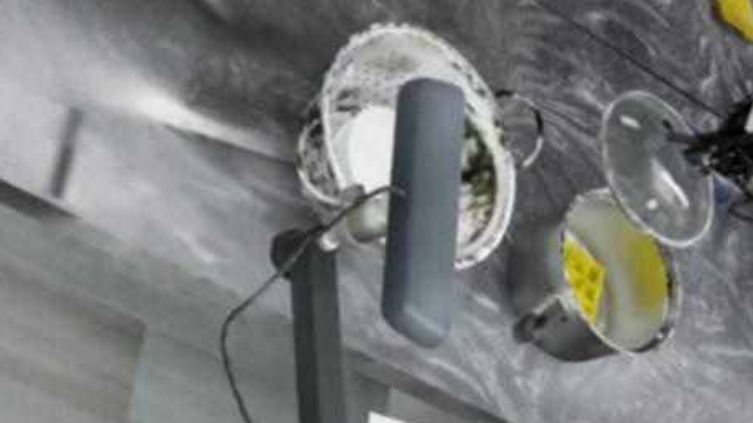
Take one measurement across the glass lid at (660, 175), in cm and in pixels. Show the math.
Actual size ≈ 17.1 cm
Opposite edges: (605, 108), (706, 231)
Size in pixels = √((706 − 605)² + (231 − 108)²) = 159 px
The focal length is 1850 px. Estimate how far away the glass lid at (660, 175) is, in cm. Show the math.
Depth = focal length × actual size ÷ size in pixels = 1850 × 17.1 ÷ 159 = 199.0 cm
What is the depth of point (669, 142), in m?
1.874
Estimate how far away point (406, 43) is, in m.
1.810
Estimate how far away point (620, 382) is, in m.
1.989
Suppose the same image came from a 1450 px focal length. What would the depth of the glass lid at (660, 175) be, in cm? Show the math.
Depth = focal length × actual size ÷ size in pixels = 1450 × 17.1 ÷ 159 = 155.9 cm
